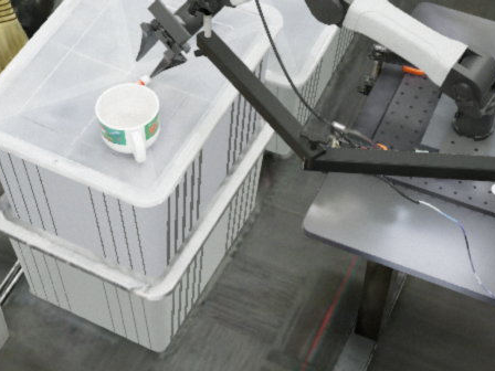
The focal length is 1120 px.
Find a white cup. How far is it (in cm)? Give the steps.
Position in the image: (120, 112)
Edges: (111, 148), (144, 86)
Span in pixels = √((144 - 111)² + (148 - 86)²) = 70 px
Physical span ≈ 13.4 cm
Depth = focal length · physical span / span in pixels = 1120 · 13.4 / 70 = 214.4 cm
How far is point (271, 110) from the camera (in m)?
1.361
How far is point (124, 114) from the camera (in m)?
2.162
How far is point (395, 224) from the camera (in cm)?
183.6
